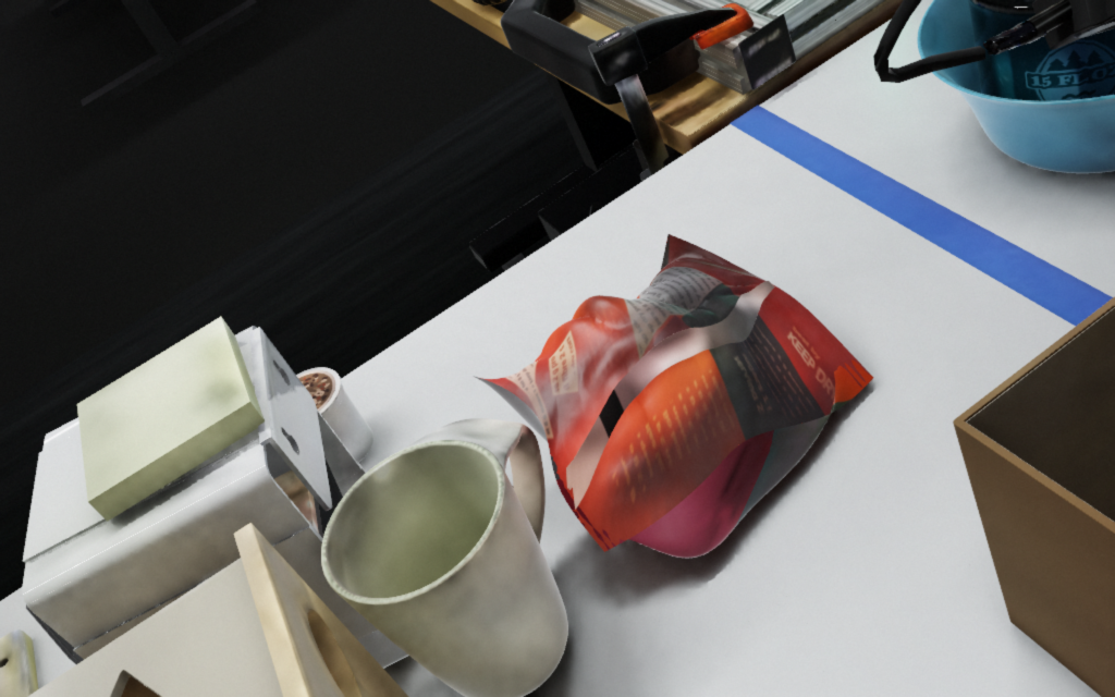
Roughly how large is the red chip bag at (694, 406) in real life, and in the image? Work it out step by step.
Physical span ≈ 11.6 cm
Opposite edges: (614, 296), (762, 498)
Span in pixels = √((762 − 614)² + (498 − 296)²) = 250 px
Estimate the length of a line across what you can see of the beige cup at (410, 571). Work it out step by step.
Physical span ≈ 8.8 cm
Opposite edges: (329, 584), (542, 550)
Span in pixels = √((542 − 329)² + (584 − 550)²) = 216 px
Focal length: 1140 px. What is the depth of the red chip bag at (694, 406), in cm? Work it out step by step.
Distance from the camera = focal length × physical span ÷ span in pixels = 1140 × 11.6 ÷ 250 = 52.9 cm
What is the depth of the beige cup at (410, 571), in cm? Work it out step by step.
Distance from the camera = focal length × physical span ÷ span in pixels = 1140 × 8.8 ÷ 216 = 46.4 cm
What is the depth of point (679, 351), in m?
0.520
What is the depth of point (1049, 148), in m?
0.590
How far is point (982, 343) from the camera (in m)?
0.546
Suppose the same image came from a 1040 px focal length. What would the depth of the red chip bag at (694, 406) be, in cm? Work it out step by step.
Distance from the camera = focal length × physical span ÷ span in pixels = 1040 × 11.6 ÷ 250 = 48.3 cm
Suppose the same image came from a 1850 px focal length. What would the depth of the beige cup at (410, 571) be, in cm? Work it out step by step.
Distance from the camera = focal length × physical span ÷ span in pixels = 1850 × 8.8 ÷ 216 = 75.4 cm
